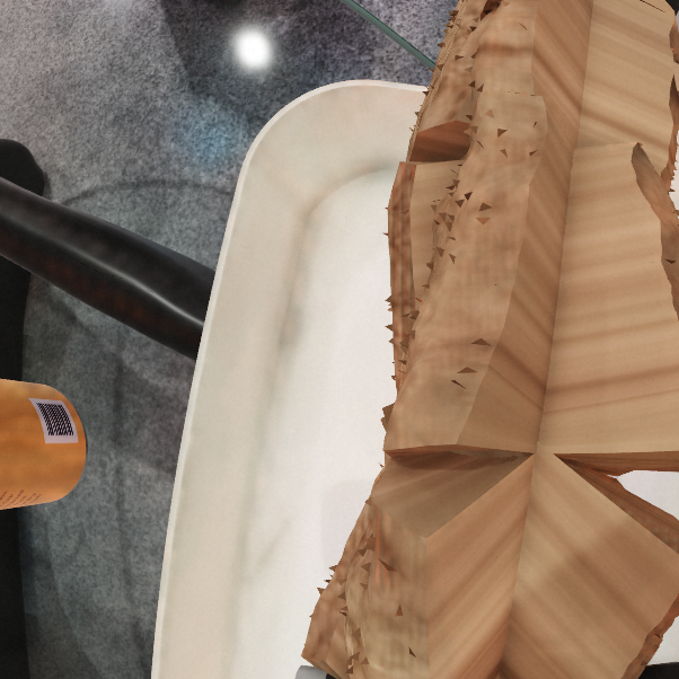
Is the spot at pixel (539, 24) in excess of 19 cm from the lens? Answer yes or no. -> No
Is the spot at pixel (443, 297) in excess of 20 cm from the lens? Answer yes or no. -> No
Is the spot at pixel (382, 142) in excess of 10 cm from the lens? Answer yes or no. -> Yes
Is the spot at pixel (302, 458) in excess of 60 cm from the lens? Answer yes or no. -> No
Is the spot at pixel (603, 170) in excess of 30 cm from the lens? Answer yes or no. -> No
Is the spot at pixel (614, 505) in excess of 20 cm from the lens? Answer yes or no. -> No
Check: the spot at pixel (640, 61) nearer than 7 cm to camera? Answer yes or no. -> No
